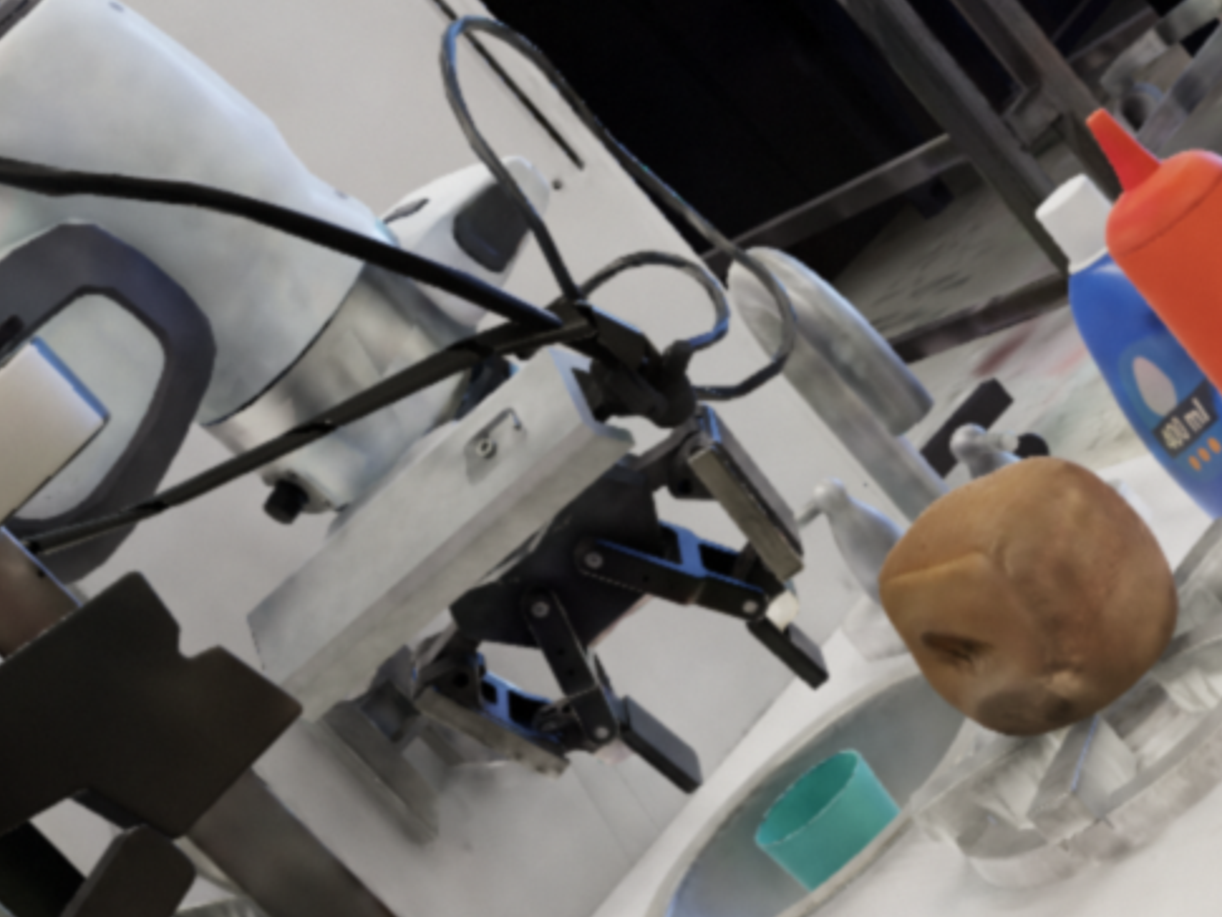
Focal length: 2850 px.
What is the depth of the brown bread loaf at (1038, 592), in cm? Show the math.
Real span ≈ 8.0 cm
Endpoints: (919, 667), (1147, 524)
Apparent span = √((1147 − 919)² + (667 − 524)²) = 269 px
Distance = focal length × real span ÷ apparent span = 2850 × 8.0 ÷ 269 = 84.8 cm
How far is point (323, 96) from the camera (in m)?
1.102
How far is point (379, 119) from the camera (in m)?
1.112
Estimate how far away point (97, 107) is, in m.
0.821
